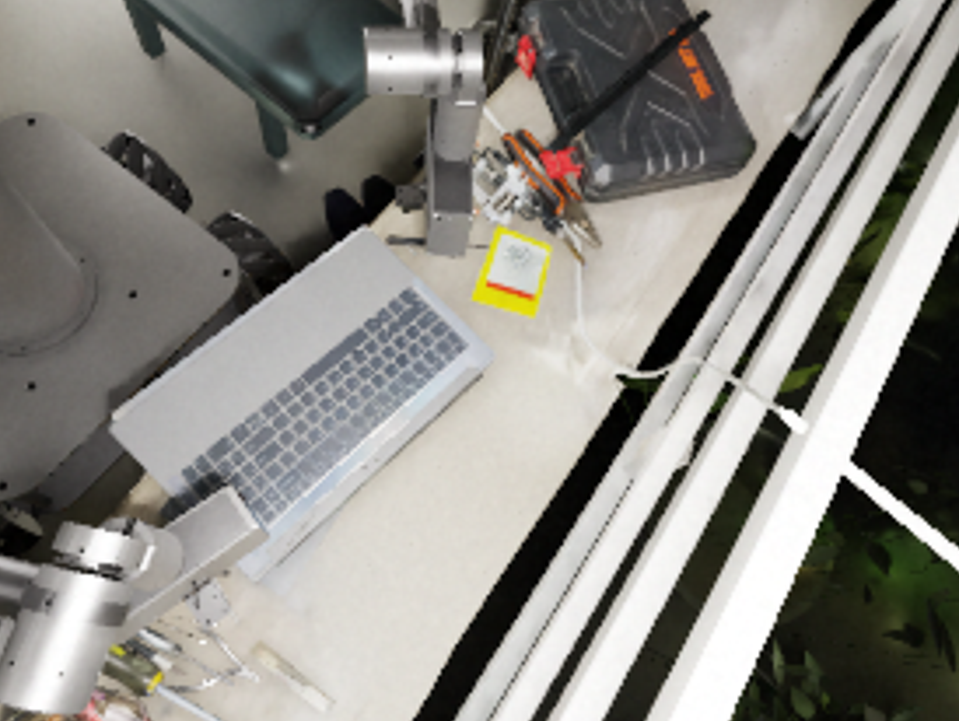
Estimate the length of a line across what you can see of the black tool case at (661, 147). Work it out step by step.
Actual size: about 14.9 cm
Edges: (622, 98), (691, 184)
Size in pixels = sqrt((691 - 622)^2 + (184 - 98)^2) = 110 px
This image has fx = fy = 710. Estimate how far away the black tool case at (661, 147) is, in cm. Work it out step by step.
Distance = focal length * actual size / size in pixels = 710 * 14.9 / 110 = 96.2 cm
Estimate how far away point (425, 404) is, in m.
0.808
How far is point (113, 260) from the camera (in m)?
1.092
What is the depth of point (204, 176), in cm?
149.6
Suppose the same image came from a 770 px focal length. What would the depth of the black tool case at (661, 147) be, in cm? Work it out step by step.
Distance = focal length * actual size / size in pixels = 770 * 14.9 / 110 = 104.3 cm
